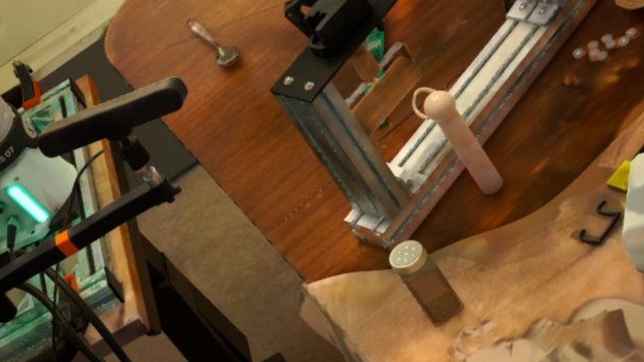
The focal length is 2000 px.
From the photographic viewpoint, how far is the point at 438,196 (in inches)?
102.36

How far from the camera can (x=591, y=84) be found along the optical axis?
2.612 metres

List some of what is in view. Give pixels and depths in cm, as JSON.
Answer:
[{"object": "wooden roller", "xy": [400, 86], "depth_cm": 254.9}, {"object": "pale cylindrical stick", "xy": [481, 172], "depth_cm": 253.7}, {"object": "silver spoon", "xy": [228, 55], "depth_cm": 308.0}, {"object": "spice jar", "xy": [428, 285], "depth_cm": 241.1}, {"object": "black bent rod", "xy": [596, 241], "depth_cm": 240.3}]

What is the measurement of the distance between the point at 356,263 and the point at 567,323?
1.186 feet

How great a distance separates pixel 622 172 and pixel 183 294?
0.805 m

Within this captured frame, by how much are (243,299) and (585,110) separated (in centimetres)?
146.0

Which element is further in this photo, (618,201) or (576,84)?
(576,84)

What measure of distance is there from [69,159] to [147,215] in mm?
1366

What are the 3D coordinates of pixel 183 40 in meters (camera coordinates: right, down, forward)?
(-0.220, -0.222, 3.178)

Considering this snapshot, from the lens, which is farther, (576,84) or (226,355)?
(226,355)

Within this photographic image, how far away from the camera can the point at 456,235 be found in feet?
8.352

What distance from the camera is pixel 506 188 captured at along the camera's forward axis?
255.9 centimetres

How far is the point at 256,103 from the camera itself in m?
2.961

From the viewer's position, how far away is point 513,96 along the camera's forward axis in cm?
265.1

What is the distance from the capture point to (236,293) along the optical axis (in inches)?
155.13

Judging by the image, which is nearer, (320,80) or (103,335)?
(320,80)

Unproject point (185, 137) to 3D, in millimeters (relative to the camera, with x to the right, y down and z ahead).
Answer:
(-204, -65, 2994)

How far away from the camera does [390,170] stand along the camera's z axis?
2536mm
